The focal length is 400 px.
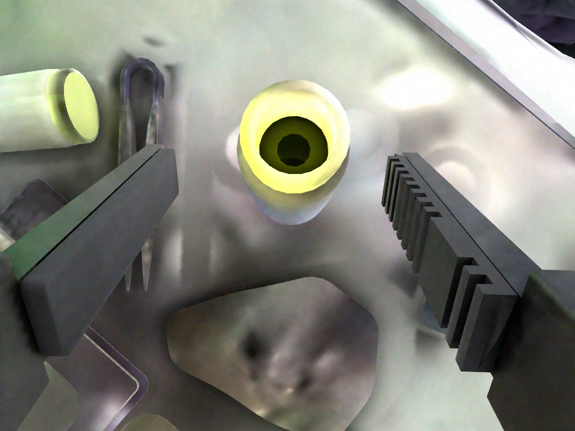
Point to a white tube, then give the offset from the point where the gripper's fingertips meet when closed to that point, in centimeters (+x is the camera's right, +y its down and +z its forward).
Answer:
(61, 104), offset (-9.5, -3.8, 7.5)

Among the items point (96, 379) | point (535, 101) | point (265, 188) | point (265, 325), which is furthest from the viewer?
point (535, 101)

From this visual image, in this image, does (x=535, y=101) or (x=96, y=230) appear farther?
(x=535, y=101)

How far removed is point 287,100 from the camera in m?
0.097

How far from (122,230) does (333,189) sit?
5.9cm

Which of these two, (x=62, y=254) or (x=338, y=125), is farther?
(x=338, y=125)

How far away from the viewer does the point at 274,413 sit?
0.184 meters

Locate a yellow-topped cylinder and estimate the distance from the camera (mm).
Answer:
(271, 131), 110 mm

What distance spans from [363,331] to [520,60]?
0.162 metres

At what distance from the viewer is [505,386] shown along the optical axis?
47 mm

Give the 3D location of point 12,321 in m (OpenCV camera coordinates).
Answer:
(-0.030, 0.012, 0.044)

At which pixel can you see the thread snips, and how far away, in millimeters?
[154, 137], 197 millimeters

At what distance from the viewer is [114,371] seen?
0.200 meters

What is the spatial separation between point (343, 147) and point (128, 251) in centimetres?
5.0

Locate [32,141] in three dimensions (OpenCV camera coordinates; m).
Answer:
(-0.115, -0.034, 0.181)

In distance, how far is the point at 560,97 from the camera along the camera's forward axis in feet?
0.684

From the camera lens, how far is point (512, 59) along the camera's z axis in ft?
0.691

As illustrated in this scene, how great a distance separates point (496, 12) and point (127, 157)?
204 mm

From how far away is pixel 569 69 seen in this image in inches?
8.24

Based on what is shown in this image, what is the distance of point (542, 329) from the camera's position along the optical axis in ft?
0.134
